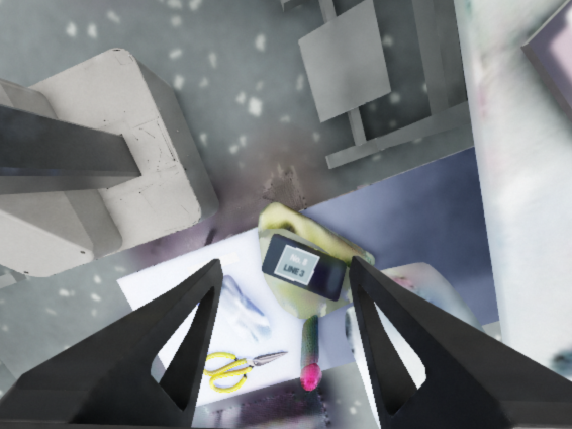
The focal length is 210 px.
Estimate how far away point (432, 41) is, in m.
0.476
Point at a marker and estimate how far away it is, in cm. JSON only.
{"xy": [310, 344], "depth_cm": 41.8}
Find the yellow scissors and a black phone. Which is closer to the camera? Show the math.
Yellow scissors: pixel (217, 372), depth ~ 45.5 cm
Black phone: pixel (285, 256), depth ~ 37.8 cm
Depths: 37.8 < 45.5
Closer to the camera: black phone
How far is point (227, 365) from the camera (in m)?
0.453
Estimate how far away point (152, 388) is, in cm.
6.2
